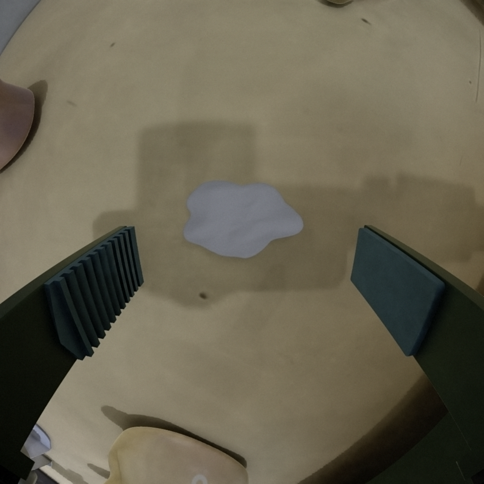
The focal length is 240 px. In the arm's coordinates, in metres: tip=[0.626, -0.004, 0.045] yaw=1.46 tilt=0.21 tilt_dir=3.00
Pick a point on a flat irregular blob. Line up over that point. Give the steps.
Flat irregular blob: pixel (213, 207)
Going straight down, the gripper lands at: (245, 243)
Offset right in the image: about -0.016 m
Offset up in the image: about 0.018 m
Image right, in the arm's axes = (cos(yaw), sin(yaw)) = (cos(1.46), sin(1.46)) = (0.111, 0.994)
Image up, in the arm's axes = (-sin(yaw), cos(yaw)) = (-0.994, 0.111)
Move = offset right * image right + offset up * image up = -0.016 * (0.111, 0.994) + 0.018 * (-0.994, 0.111) = (-0.020, -0.014) m
New position = tip + move = (0.626, -0.004) + (-0.020, -0.014) = (0.606, -0.018) m
Distance to move = sqrt((-0.020)^2 + (-0.014)^2) = 0.024 m
Lined up before moving (within 0.02 m)? 0.024 >= 0.02, so no
